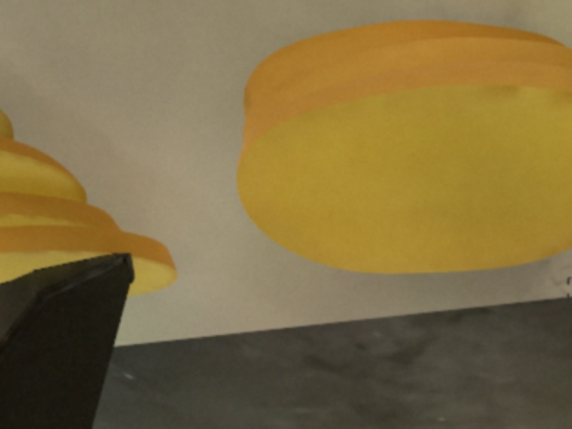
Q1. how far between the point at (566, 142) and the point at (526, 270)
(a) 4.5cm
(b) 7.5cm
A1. (b)

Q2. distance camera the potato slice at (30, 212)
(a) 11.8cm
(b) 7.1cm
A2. (a)

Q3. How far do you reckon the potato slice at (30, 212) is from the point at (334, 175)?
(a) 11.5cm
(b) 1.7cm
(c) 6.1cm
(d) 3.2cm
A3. (c)

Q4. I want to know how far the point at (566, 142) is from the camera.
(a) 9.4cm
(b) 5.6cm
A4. (a)

